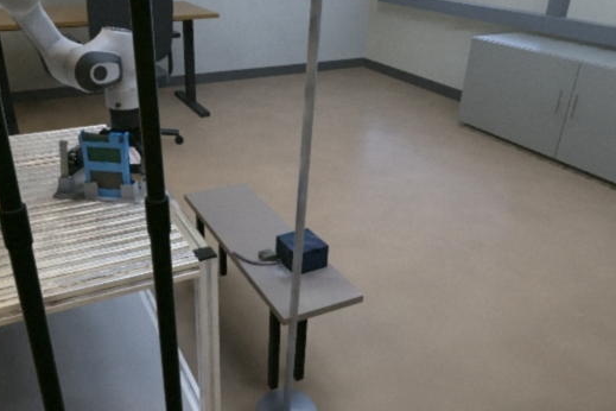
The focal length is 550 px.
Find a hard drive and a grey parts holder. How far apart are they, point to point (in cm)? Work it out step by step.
Hard drive: pixel (110, 166), depth: about 128.7 cm
Grey parts holder: pixel (69, 191), depth: about 133.6 cm
Difference across the image: about 12.9 cm
Depth difference = 133.6 - 128.7 = 4.9 cm
Total distance = sqrt(difference across the image^2 + depth difference^2) = sqrt(12.9^2 + 4.9^2) = 13.8 cm
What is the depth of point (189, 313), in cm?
198.0
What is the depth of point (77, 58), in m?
1.15
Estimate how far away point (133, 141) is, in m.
1.32
